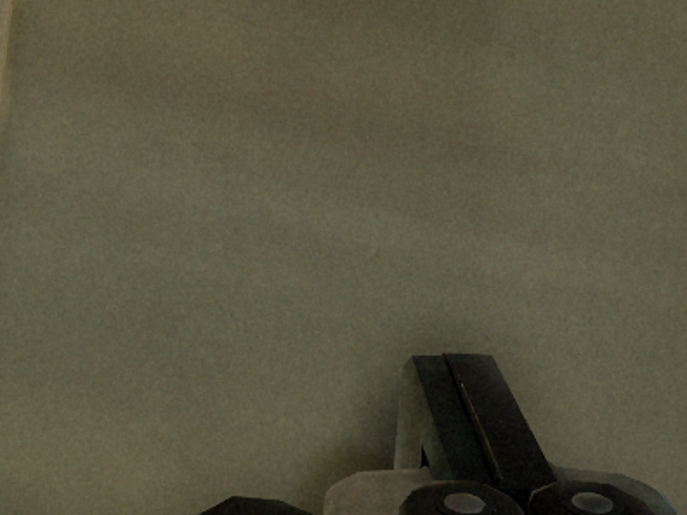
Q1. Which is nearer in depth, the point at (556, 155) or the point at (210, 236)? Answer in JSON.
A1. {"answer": "point at (210, 236)"}

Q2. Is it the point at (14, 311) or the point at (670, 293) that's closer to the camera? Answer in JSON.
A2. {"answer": "point at (14, 311)"}

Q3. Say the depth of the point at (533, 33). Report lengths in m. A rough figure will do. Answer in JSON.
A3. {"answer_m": 0.23}

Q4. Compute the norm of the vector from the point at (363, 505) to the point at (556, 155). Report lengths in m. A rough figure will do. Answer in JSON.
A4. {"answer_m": 0.10}

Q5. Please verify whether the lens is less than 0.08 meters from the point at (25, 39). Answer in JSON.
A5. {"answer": false}

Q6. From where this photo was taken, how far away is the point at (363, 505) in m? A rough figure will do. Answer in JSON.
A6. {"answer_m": 0.14}

